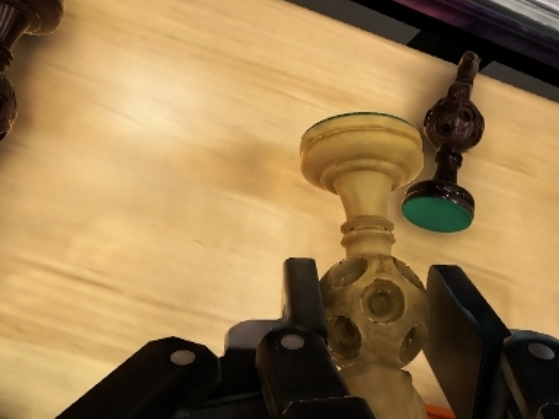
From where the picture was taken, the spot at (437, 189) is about eleven inches away.
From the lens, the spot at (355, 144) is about six inches away.
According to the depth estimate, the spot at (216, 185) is eleven inches from the camera.
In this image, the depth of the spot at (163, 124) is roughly eleven inches.
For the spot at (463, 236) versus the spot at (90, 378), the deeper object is the spot at (463, 236).
